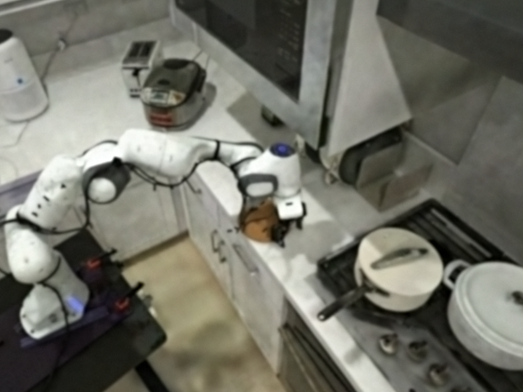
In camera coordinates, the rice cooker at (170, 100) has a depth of 1.63m.
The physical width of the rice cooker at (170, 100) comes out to 0.29m.
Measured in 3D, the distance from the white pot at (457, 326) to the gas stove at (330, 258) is 0.35m.
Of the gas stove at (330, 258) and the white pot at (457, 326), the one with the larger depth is the gas stove.
